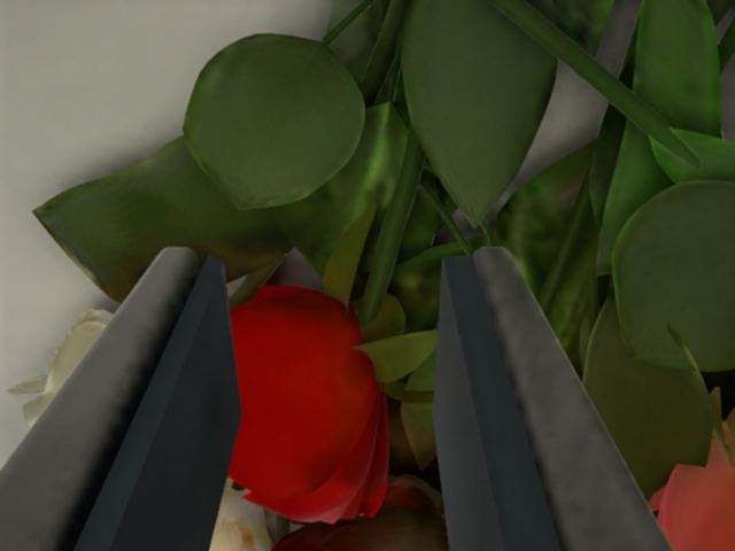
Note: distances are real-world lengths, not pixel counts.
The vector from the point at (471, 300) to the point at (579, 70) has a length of 9 centimeters.
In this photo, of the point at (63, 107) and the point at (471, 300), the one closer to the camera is the point at (471, 300).
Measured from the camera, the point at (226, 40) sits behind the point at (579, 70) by 4 centimeters.
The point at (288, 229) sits 17 centimeters from the camera.
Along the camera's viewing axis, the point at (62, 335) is 22 centimeters out.
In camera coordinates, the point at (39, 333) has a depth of 22 centimeters.
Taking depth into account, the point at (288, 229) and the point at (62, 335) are 10 centimeters apart.
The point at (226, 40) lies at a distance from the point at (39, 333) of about 12 centimeters.
